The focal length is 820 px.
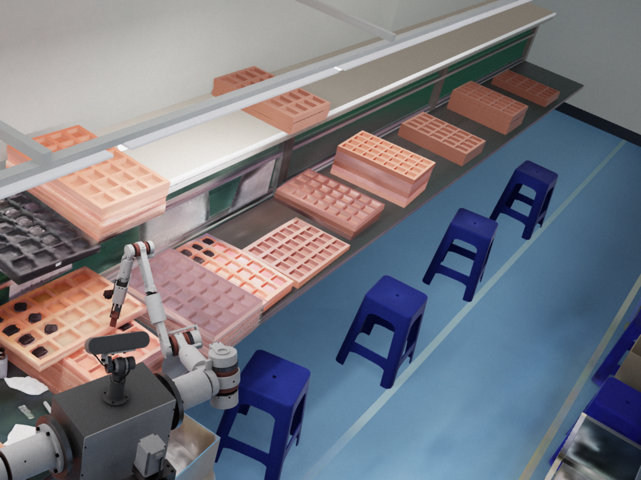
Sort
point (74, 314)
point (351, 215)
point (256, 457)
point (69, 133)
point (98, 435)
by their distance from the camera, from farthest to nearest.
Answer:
1. point (351, 215)
2. point (256, 457)
3. point (69, 133)
4. point (74, 314)
5. point (98, 435)

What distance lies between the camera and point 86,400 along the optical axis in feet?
6.85

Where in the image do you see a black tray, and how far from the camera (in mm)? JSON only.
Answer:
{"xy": [69, 243], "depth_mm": 2750}

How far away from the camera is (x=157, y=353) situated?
2.94 m

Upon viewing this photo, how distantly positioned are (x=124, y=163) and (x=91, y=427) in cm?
131.2

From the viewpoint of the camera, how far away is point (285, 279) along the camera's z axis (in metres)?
3.69

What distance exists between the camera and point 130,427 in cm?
209.3

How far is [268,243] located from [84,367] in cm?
137.3

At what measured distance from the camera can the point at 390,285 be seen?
14.784 feet

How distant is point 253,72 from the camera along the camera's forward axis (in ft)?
13.86

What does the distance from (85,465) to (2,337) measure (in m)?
0.90

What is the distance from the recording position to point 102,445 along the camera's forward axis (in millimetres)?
2053

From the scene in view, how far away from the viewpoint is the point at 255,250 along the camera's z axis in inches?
153.37

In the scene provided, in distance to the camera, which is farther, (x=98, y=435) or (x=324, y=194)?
(x=324, y=194)

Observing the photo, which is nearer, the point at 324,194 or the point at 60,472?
the point at 60,472

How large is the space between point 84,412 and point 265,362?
1725 millimetres

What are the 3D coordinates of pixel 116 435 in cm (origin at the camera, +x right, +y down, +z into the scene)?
(-51.6, 49.6, 207.1)

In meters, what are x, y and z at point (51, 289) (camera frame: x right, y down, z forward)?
(-0.996, 0.185, 3.027)
